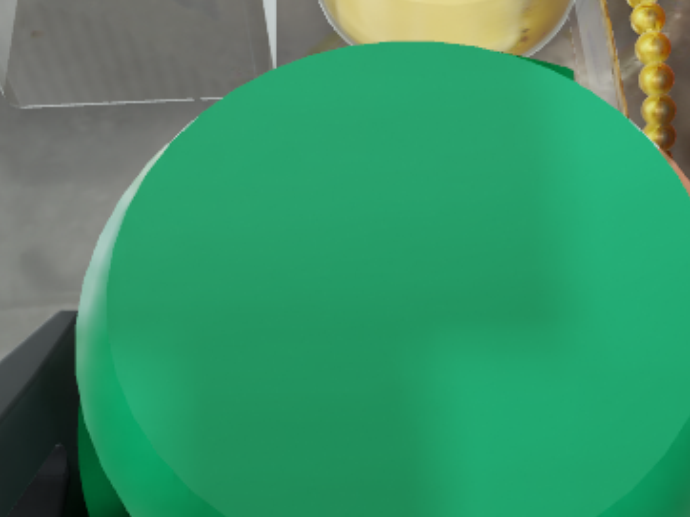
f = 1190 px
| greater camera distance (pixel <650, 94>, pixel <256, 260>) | pixel <650, 94> |
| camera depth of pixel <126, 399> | 9.7cm |
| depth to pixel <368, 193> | 10.6cm |
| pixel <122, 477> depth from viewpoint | 9.8cm |
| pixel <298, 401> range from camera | 9.6cm |
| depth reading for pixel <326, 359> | 9.8cm |
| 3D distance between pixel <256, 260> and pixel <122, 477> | 2.1cm |
